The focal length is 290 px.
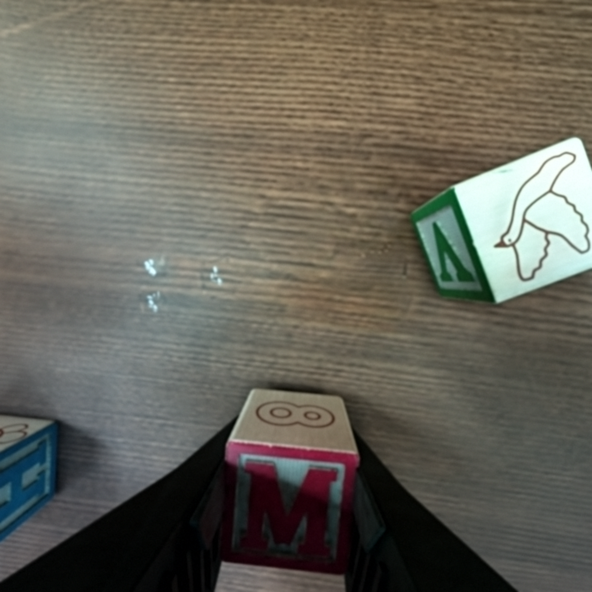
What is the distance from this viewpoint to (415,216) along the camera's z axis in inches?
3.61

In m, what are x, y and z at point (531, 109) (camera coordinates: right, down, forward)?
(0.076, -0.060, 0.093)

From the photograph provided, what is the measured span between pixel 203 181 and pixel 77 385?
3.42 inches

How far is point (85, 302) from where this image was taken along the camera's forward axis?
103 millimetres

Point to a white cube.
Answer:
(495, 225)

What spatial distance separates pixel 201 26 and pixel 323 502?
0.145 meters

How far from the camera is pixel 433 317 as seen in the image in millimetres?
98

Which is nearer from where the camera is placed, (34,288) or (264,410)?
(264,410)

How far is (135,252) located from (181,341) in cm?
3.5

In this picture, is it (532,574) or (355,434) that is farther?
(532,574)

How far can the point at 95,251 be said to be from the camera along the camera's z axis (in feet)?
0.335

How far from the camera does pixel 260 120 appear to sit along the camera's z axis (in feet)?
0.319

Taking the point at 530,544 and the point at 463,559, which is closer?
the point at 463,559

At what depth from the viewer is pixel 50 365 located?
0.105 metres

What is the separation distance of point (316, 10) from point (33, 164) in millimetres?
110

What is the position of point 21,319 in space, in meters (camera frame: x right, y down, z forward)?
(-0.100, 0.009, 0.105)

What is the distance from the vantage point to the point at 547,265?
0.218 ft

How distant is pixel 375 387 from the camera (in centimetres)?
10.0
